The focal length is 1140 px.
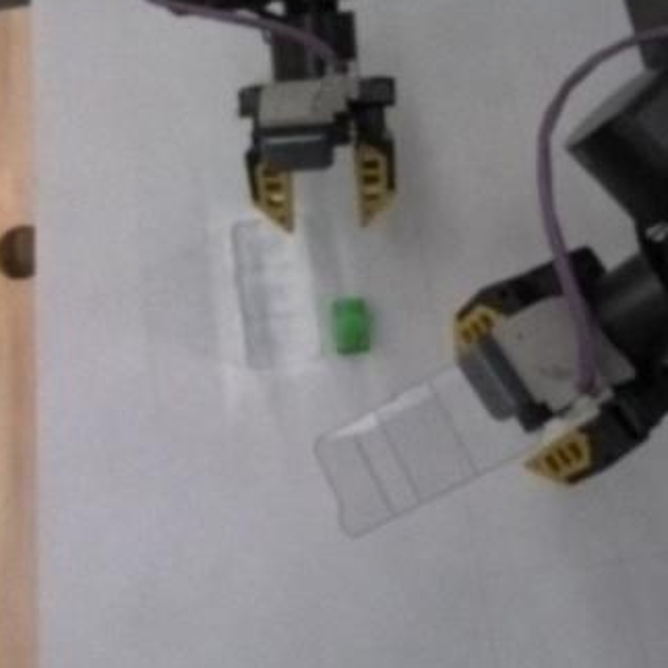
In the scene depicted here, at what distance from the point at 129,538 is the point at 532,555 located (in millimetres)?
273

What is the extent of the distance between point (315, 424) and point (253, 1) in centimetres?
30.4

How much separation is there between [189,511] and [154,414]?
77 mm

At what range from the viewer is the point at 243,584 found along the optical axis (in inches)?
30.75

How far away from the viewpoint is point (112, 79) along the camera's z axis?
0.937m

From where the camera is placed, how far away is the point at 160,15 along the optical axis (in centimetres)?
95.9

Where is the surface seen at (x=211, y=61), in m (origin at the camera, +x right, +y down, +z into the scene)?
(-0.102, -0.230, 0.939)

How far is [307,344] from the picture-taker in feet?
2.762

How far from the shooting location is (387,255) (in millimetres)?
865

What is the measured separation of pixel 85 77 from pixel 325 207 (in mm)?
243

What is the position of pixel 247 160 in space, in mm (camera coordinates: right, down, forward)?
(-56, -112, 726)

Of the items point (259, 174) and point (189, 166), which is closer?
point (259, 174)

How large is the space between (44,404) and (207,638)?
0.683 ft

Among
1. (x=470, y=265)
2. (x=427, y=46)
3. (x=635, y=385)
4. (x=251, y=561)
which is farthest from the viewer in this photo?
(x=427, y=46)

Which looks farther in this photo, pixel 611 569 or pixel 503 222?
pixel 503 222

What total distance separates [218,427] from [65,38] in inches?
14.96

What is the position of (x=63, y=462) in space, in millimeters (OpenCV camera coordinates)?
(-196, 92, 818)

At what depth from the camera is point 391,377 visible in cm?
82.9

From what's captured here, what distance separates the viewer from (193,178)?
2.946 feet

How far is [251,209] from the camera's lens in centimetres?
88.5

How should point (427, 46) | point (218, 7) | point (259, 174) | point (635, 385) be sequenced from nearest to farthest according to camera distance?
1. point (635, 385)
2. point (218, 7)
3. point (259, 174)
4. point (427, 46)

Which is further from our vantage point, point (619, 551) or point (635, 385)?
point (619, 551)

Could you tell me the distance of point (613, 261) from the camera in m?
0.854
